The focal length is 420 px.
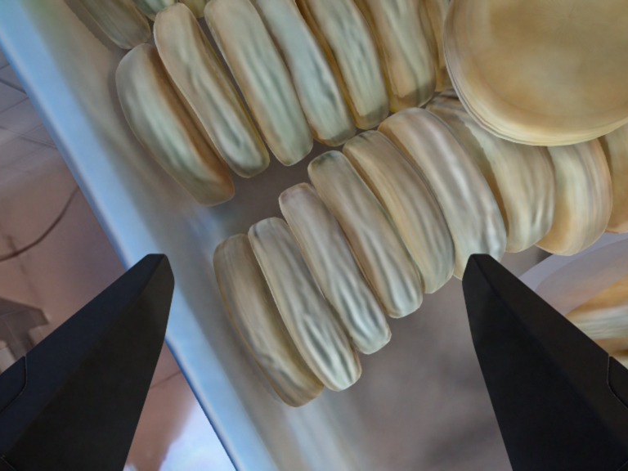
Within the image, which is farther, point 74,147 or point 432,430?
point 432,430

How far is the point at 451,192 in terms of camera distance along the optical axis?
0.623 feet

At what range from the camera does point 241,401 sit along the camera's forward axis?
7.13 inches

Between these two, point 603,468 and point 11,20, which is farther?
point 11,20

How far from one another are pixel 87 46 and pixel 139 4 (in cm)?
3.6

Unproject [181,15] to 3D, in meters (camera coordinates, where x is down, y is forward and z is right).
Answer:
(-0.105, 0.202, -0.063)

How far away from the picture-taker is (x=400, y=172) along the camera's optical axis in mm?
190

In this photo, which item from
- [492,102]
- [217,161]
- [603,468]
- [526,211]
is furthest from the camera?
[217,161]

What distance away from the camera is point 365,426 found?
28.6 centimetres

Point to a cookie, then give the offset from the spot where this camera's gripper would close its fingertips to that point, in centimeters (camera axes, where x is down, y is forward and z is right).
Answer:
(352, 284), offset (1.5, 9.2, 1.7)

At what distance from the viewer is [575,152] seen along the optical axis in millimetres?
188

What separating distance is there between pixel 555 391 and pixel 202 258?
182 millimetres

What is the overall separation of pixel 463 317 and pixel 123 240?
0.22 m

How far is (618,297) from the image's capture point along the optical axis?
20.4 cm

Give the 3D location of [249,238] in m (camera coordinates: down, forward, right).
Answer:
(0.002, 0.216, -0.033)

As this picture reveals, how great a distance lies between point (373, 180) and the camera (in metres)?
0.20

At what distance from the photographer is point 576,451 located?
0.209 feet
